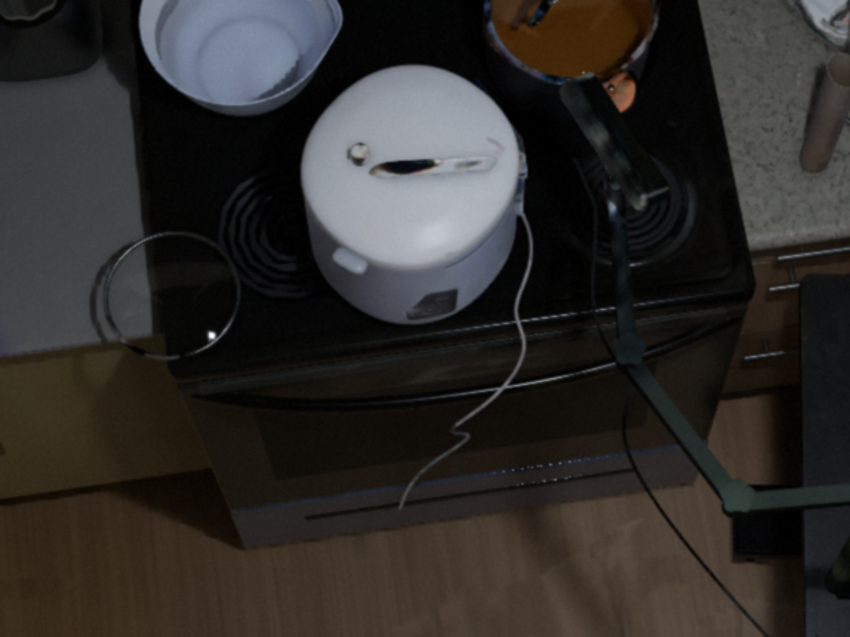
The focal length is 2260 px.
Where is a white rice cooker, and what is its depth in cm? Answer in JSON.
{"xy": [395, 229], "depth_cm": 267.0}
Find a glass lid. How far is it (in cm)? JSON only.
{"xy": [184, 291], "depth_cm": 287.8}
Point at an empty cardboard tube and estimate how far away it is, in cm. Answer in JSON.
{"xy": [823, 122], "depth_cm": 288.5}
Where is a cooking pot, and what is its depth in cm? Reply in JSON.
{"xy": [548, 108], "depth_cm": 294.5}
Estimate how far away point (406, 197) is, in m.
2.678
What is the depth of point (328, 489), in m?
3.451
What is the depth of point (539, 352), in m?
2.999
